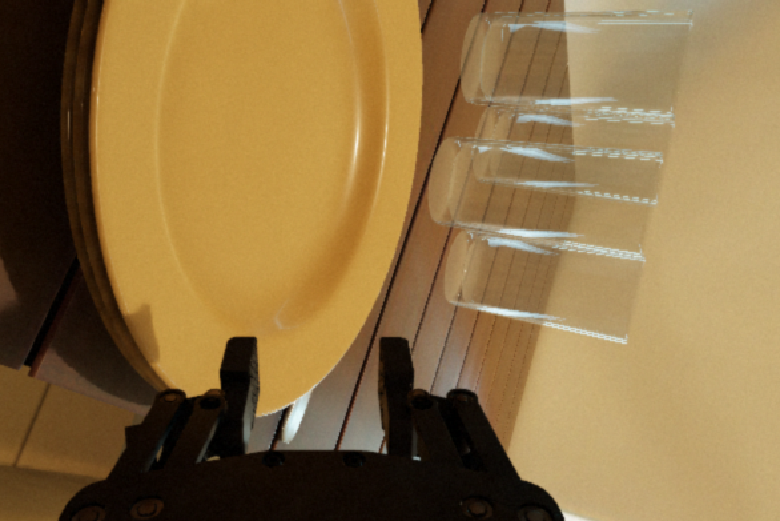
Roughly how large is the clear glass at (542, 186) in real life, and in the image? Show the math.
Physical span ~ 15.0 cm
Edges: (431, 167), (653, 206)
Span in the image = sqrt((653 - 431)**2 + (206 - 167)**2) = 225 px
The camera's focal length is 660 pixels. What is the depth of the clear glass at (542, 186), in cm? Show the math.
Depth = focal length * physical span / span in the image = 660 * 15.0 / 225 = 44.0 cm
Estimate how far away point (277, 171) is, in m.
0.278
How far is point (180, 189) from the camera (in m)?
0.228
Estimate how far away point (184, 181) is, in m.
0.229
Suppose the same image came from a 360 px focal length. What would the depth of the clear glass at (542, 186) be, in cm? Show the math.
Depth = focal length * physical span / span in the image = 360 * 15.0 / 225 = 24.0 cm
